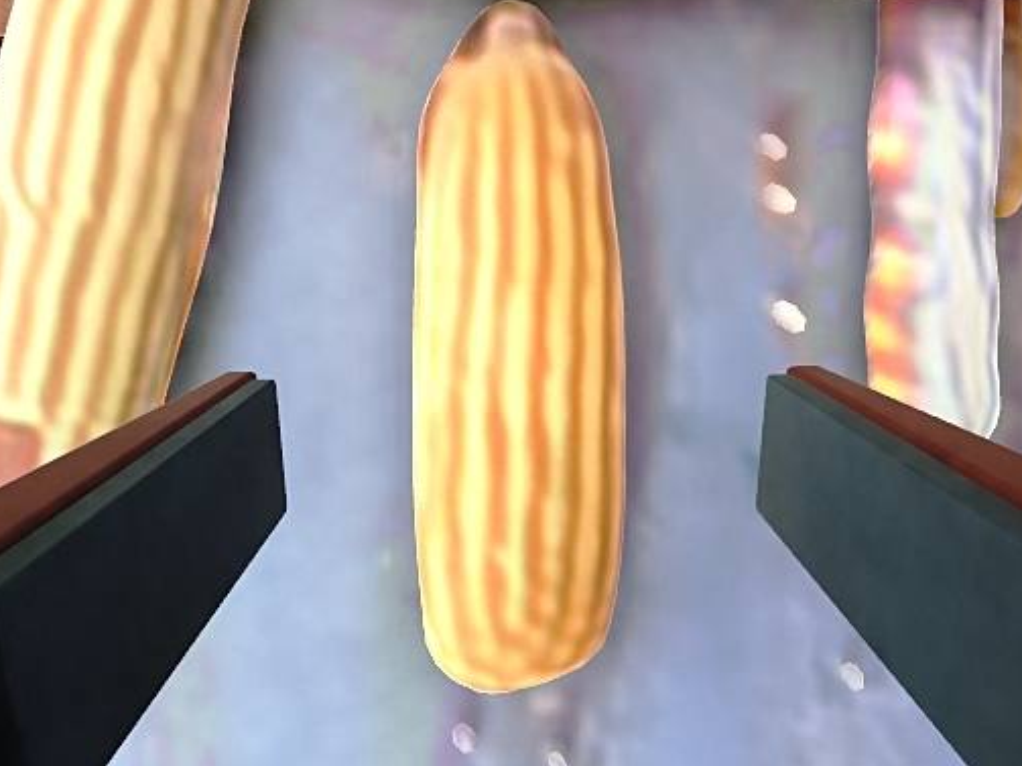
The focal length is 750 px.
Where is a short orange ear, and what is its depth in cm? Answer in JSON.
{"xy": [531, 206], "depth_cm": 15.1}
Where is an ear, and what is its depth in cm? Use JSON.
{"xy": [45, 285], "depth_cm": 15.1}
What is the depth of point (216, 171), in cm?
17.8
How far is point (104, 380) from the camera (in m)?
0.158
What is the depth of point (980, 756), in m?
0.055
